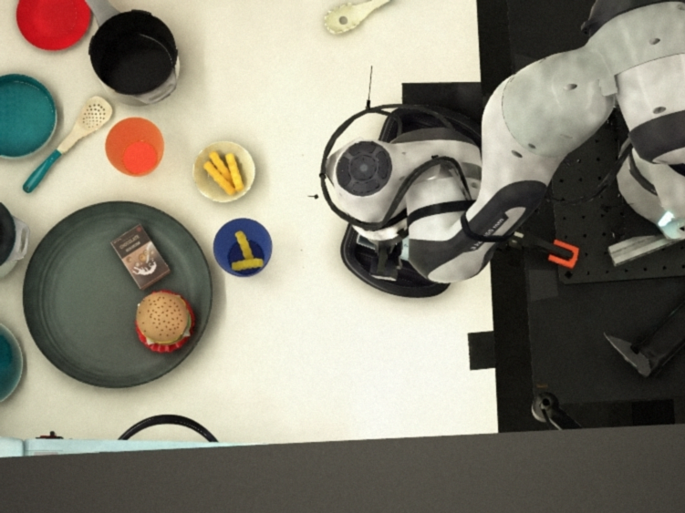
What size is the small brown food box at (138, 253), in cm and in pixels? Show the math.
Actual span ≈ 7.6 cm
Edge pixels: (125, 233), (156, 281)
Apparent span = √((156 - 125)² + (281 - 233)²) = 57 px
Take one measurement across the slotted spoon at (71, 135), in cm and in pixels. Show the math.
Actual span ≈ 15.9 cm
Edge pixels: (22, 185), (106, 101)
Apparent span = √((106 - 22)² + (185 - 101)²) = 119 px
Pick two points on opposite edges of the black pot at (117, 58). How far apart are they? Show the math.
Actual span ≈ 12.7 cm
Edge pixels: (130, 11), (137, 106)
Apparent span = √((137 - 130)² + (106 - 11)²) = 95 px
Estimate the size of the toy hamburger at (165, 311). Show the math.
Actual span ≈ 8.3 cm
Edge pixels: (165, 289), (165, 351)
Apparent span = 351 - 289 = 62 px
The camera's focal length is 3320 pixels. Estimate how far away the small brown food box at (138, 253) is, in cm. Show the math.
Distance = focal length · actual span / apparent span = 3320 · 7.6 / 57 = 442.7 cm
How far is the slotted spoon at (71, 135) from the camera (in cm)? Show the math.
Distance = focal length · actual span / apparent span = 3320 · 15.9 / 119 = 443.6 cm
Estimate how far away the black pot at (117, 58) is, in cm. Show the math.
Distance = focal length · actual span / apparent span = 3320 · 12.7 / 95 = 443.8 cm
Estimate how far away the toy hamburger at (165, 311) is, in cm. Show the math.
Distance = focal length · actual span / apparent span = 3320 · 8.3 / 62 = 444.5 cm
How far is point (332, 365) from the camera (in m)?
4.405
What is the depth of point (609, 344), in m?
4.391
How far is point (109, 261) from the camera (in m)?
4.419
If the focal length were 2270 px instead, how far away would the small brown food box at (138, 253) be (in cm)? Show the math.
Distance = focal length · actual span / apparent span = 2270 · 7.6 / 57 = 302.7 cm
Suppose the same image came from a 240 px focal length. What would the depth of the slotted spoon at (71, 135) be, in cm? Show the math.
Distance = focal length · actual span / apparent span = 240 · 15.9 / 119 = 32.1 cm
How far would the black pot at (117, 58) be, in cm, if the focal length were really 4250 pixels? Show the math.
Distance = focal length · actual span / apparent span = 4250 · 12.7 / 95 = 568.2 cm
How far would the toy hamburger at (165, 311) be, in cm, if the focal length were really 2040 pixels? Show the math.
Distance = focal length · actual span / apparent span = 2040 · 8.3 / 62 = 273.1 cm
